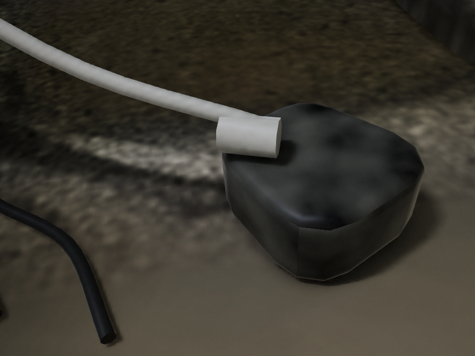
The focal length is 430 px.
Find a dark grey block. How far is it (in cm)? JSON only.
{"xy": [297, 203], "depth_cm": 15.2}
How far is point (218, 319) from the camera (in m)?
0.159
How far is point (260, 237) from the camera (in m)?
0.173
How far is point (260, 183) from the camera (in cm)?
16.1
